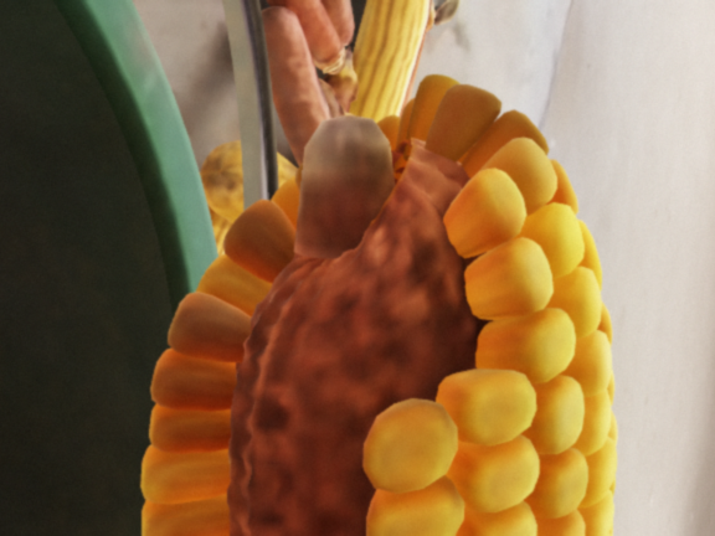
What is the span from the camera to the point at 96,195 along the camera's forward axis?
24.3cm

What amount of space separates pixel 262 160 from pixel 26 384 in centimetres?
8.6

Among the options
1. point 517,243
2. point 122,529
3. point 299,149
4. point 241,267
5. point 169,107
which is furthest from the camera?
point 299,149

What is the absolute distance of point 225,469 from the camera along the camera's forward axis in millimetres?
103

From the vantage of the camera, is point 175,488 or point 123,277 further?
point 123,277

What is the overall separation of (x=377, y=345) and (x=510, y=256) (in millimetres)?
14

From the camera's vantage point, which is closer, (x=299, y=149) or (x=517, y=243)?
(x=517, y=243)

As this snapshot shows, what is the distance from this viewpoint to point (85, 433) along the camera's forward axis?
10.63 inches

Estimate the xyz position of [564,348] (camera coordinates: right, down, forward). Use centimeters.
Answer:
(1.8, 0.7, 8.8)

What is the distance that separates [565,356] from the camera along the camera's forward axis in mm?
89

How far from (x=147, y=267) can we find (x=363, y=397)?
0.167m

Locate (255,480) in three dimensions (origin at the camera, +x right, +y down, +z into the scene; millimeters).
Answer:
(-10, 20, 97)

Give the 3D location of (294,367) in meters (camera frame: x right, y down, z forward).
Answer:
(-0.006, 0.009, 0.094)

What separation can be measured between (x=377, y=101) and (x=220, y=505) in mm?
666

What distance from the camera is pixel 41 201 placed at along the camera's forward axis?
251mm

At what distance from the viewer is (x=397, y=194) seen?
0.097 metres

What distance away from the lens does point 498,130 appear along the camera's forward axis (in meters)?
0.098

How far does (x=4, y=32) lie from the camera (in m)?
0.218

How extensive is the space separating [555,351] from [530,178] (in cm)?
1.5

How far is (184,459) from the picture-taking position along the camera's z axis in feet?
0.336

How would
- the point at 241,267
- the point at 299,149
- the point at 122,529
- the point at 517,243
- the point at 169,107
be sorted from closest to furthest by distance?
the point at 517,243 < the point at 241,267 < the point at 169,107 < the point at 122,529 < the point at 299,149
